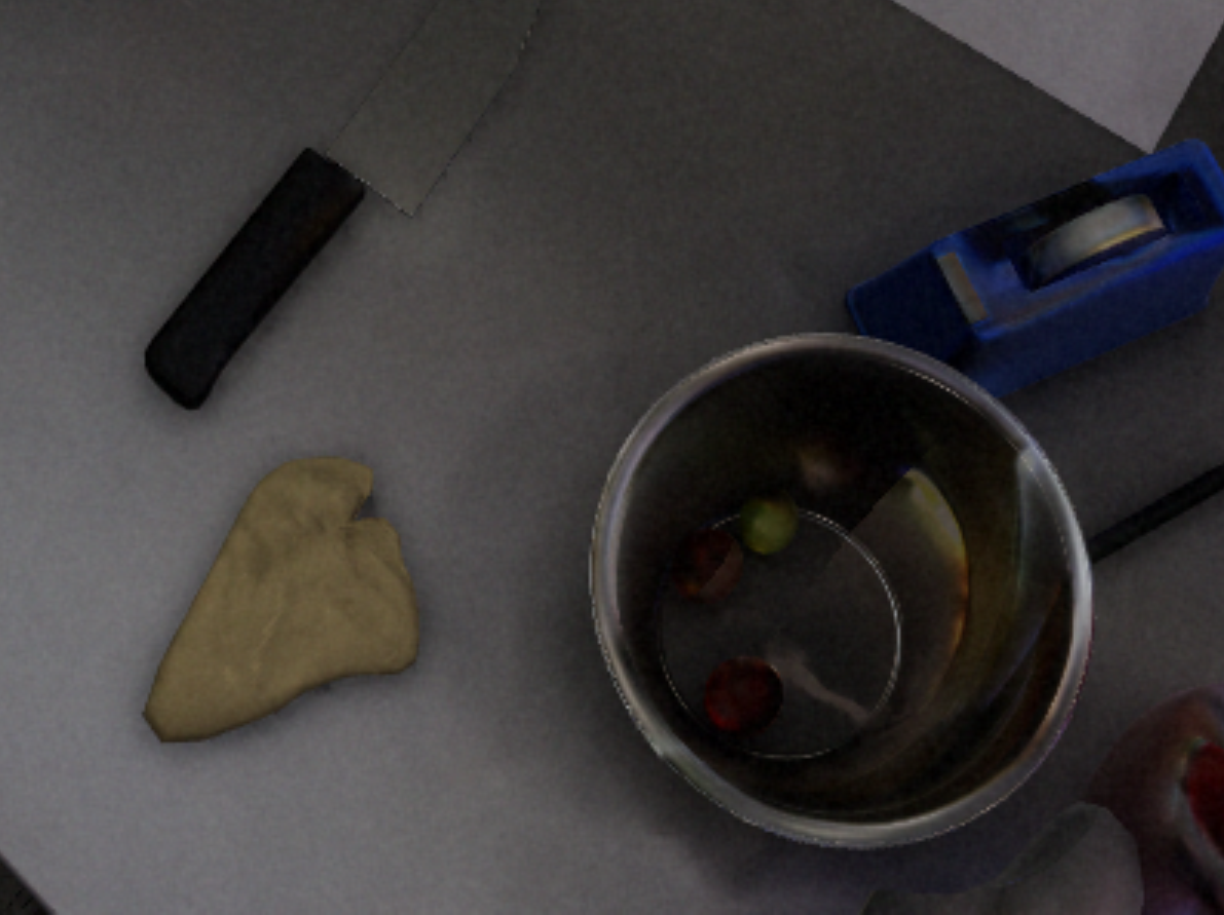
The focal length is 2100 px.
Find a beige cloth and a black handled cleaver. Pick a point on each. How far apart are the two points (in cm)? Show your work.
Beige cloth: at (257, 654), depth: about 78.3 cm
Black handled cleaver: at (436, 63), depth: about 88.9 cm
Gap in the image plane: about 23.8 cm
Depth gap = 88.9 - 78.3 = 10.6 cm
Distance = sqrt(gap in the image plane^2 + depth gap^2) = sqrt(23.8^2 + 10.6^2) = 26.1 cm
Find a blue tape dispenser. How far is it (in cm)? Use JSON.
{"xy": [1139, 278], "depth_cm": 80.9}
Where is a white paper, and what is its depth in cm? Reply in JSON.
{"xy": [1062, 23], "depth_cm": 93.5}
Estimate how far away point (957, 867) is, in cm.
80.4
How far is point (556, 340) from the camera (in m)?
0.856
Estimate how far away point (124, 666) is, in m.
0.790
